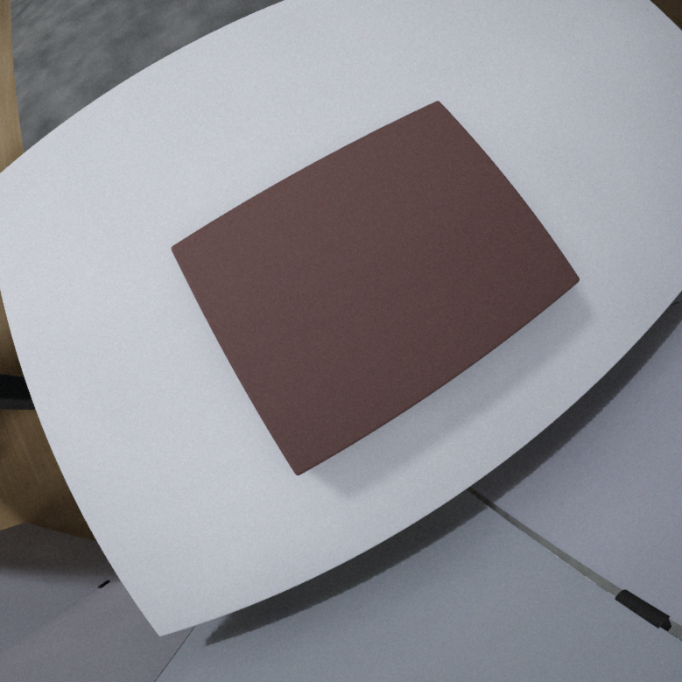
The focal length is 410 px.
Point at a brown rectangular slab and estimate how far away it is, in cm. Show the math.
Location: (372, 278)
Edge pixels: (308, 165), (443, 386)
Size in the image = √((443 − 308)² + (386 − 165)²) = 259 px
Real size ≈ 22.3 cm
Depth = focal length × real size ÷ size in the image = 410 × 22.3 ÷ 259 = 35.3 cm
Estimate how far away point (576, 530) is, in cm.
22.1
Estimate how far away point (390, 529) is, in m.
0.32
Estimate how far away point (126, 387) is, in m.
0.37
